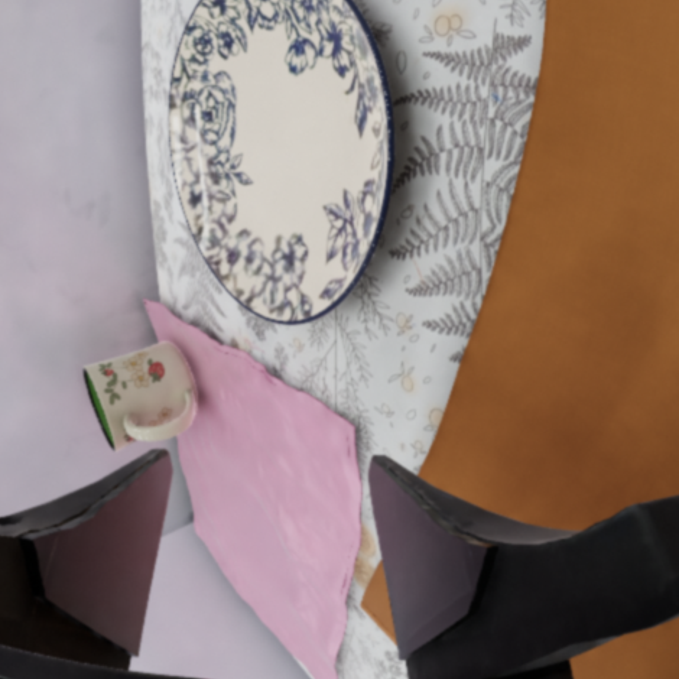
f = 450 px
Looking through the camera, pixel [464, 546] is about 0.07 meters away.
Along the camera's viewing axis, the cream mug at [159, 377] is 0.45 meters out.
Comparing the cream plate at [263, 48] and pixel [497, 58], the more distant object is the cream plate at [263, 48].
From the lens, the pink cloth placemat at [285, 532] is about 0.39 meters away.
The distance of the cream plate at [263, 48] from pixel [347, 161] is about 0.09 meters.
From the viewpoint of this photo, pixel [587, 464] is 0.16 meters away.
